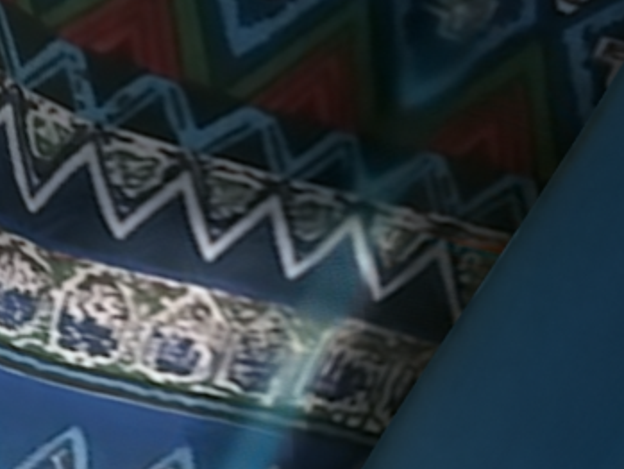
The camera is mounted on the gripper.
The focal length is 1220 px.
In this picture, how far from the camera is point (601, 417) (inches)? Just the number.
6.3
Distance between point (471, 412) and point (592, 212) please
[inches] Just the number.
1.7
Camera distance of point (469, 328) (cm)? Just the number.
25.5
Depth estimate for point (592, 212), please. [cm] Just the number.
21.1
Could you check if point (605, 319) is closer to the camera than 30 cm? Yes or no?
yes
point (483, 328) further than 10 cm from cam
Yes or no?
yes
